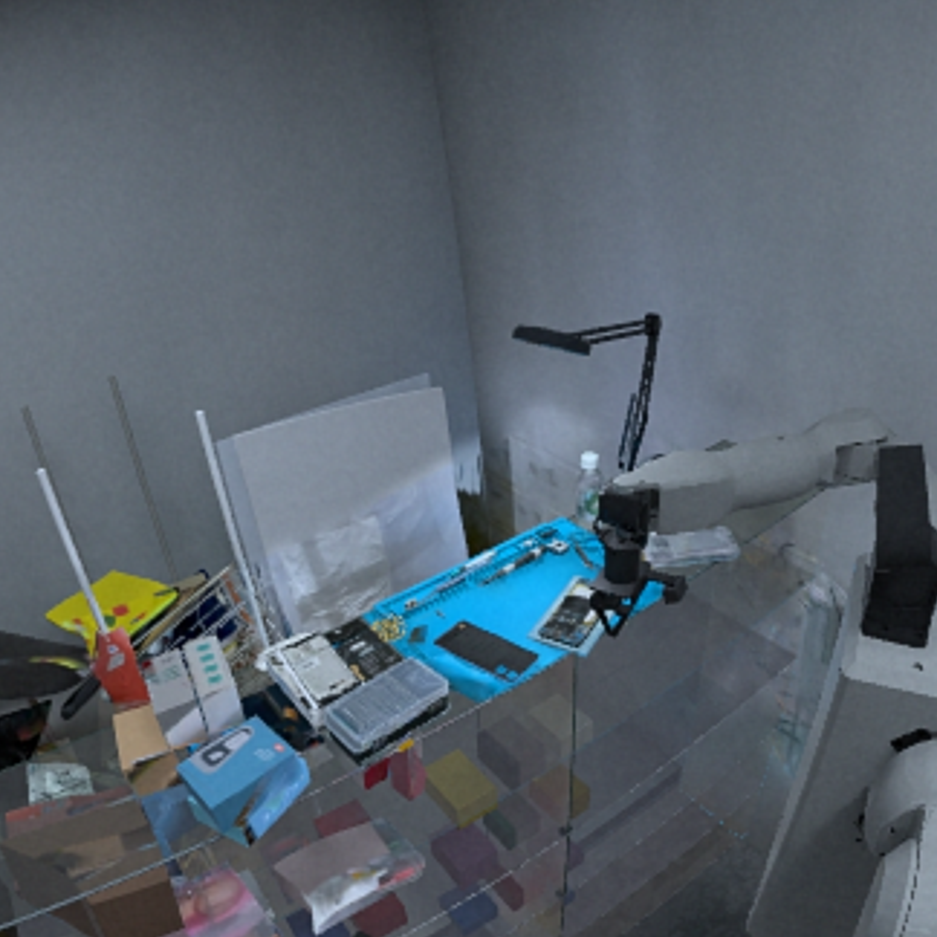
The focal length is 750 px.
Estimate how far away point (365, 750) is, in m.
0.987
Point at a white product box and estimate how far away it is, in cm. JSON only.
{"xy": [200, 666], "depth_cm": 103.3}
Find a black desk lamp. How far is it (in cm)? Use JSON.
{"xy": [545, 334], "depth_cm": 110.1}
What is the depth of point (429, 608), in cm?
128.8
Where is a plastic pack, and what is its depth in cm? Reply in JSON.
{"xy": [354, 874], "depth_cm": 106.5}
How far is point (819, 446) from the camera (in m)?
0.988
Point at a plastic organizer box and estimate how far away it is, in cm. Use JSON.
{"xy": [417, 707], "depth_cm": 101.8}
